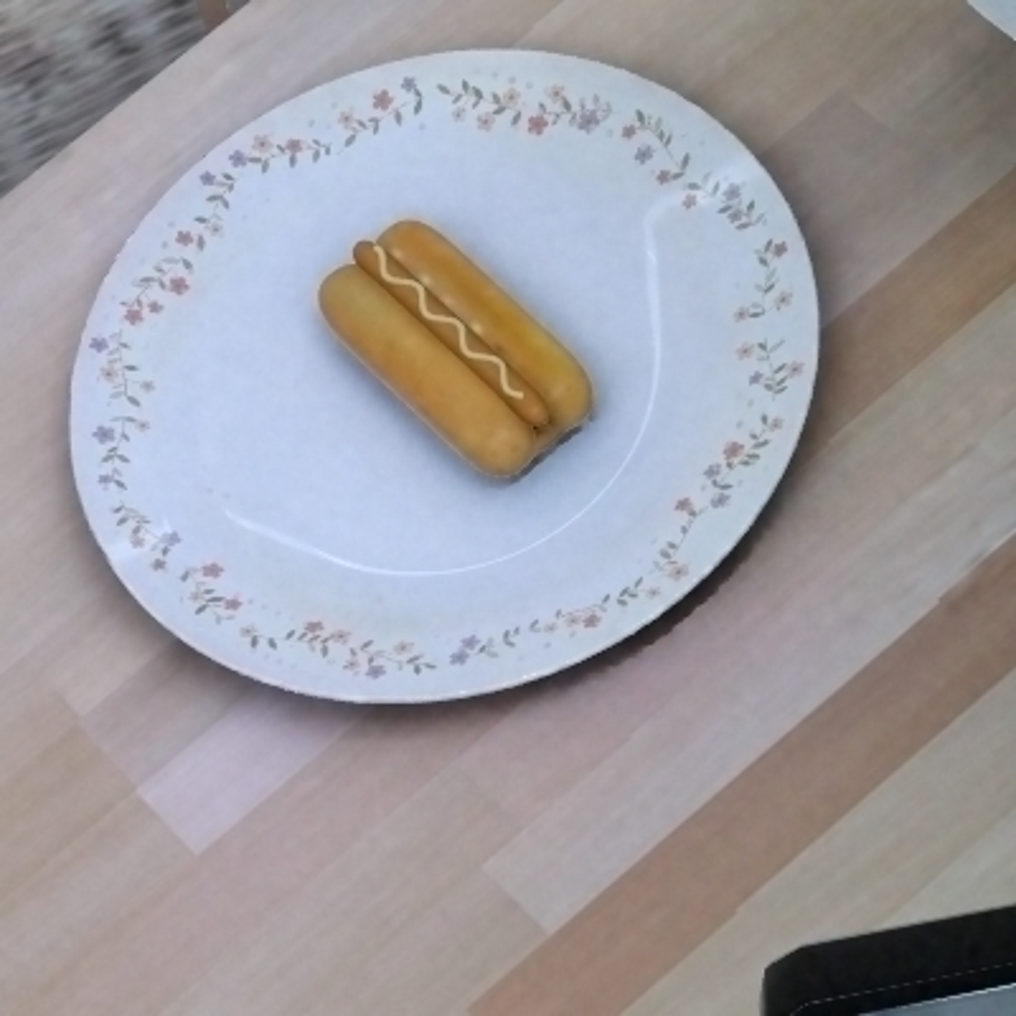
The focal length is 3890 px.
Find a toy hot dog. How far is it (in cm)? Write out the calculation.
Pixel: (483, 356)
Opposite edges: (404, 402), (507, 292)
Apparent size = sqrt((507 - 404)**2 + (402 - 292)**2) = 151 px
Actual size ~ 5.0 cm
Distance = focal length * actual size / apparent size = 3890 * 5.0 / 151 = 128.8 cm
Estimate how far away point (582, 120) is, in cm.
132.8
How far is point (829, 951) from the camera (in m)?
0.532
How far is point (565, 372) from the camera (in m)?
1.262
